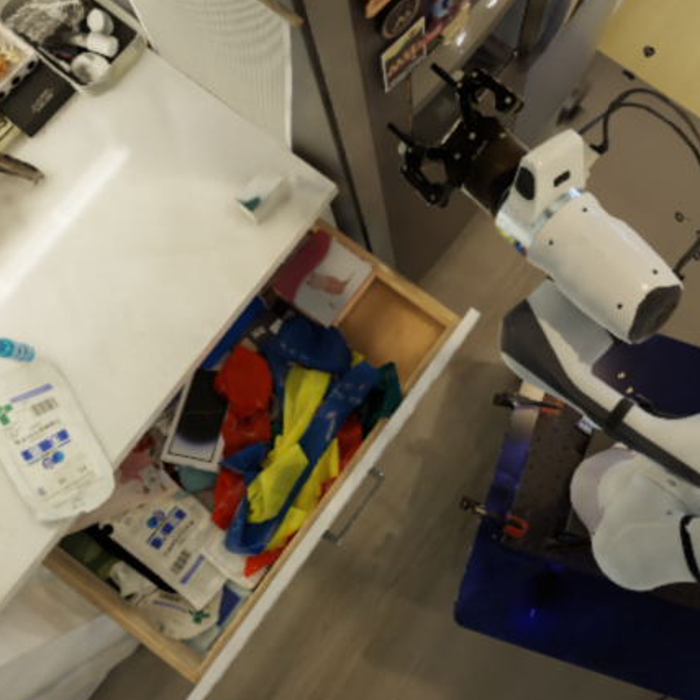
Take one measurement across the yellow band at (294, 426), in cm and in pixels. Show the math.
Real span ~ 26.3 cm
Opposite edges: (262, 521), (314, 370)
Span in pixels = sqrt((314 - 262)**2 + (521 - 370)**2) = 160 px
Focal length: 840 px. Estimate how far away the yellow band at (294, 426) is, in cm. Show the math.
Depth = focal length * real span / span in pixels = 840 * 26.3 / 160 = 138.1 cm
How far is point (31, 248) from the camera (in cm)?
135.8
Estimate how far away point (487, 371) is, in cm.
227.2
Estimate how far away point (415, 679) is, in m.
2.112
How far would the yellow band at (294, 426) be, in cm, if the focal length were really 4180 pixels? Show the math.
Depth = focal length * real span / span in pixels = 4180 * 26.3 / 160 = 687.1 cm
